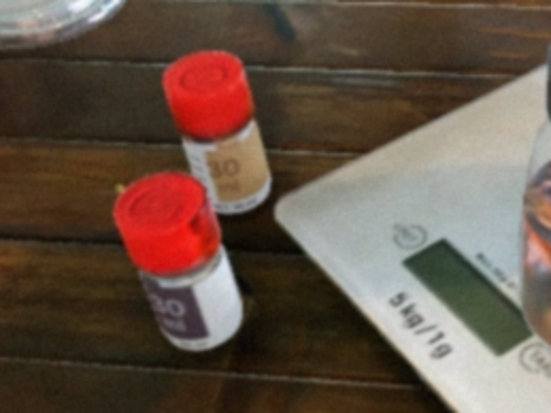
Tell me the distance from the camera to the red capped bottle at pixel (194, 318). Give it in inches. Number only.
11.3
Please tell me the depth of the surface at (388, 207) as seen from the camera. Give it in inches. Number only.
12.1
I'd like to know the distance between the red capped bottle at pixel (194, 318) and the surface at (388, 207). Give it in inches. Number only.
2.8
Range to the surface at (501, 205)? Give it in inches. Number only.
11.7
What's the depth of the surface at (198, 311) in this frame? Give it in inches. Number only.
11.2
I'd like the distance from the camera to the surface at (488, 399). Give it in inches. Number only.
9.7
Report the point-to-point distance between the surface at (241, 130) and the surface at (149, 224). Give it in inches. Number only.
2.7
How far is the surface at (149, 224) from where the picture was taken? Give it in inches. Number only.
10.5
